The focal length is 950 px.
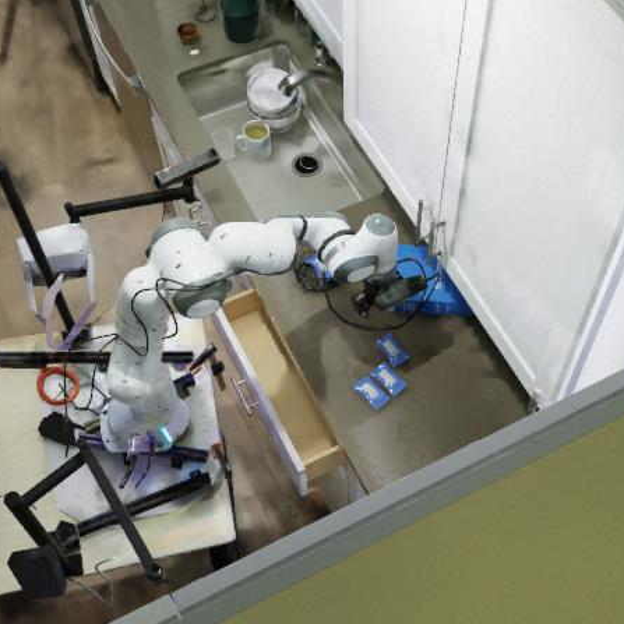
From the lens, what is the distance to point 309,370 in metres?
2.463

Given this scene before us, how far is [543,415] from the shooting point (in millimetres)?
873

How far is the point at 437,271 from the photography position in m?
2.551

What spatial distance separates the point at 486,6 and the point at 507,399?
1.186 metres

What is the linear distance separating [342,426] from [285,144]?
1174 millimetres

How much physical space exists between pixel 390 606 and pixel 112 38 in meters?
2.952

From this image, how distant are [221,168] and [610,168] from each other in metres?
1.691

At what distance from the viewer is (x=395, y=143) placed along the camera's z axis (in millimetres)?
2084

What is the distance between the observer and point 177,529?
2365 millimetres

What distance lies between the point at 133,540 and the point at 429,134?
98.8 centimetres

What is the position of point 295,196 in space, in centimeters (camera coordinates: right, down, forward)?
(-5.1, -37.0, 305.6)

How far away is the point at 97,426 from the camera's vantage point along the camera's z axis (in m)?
2.487

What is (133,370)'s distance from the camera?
83.33 inches

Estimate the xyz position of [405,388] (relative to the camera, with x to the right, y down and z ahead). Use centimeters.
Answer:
(24.1, 19.7, 242.2)

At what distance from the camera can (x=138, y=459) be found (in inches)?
96.88

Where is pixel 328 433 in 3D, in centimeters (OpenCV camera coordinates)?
(4.7, 32.6, 255.5)

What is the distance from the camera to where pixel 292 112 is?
312.6 cm

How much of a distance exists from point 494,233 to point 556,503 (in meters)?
1.018
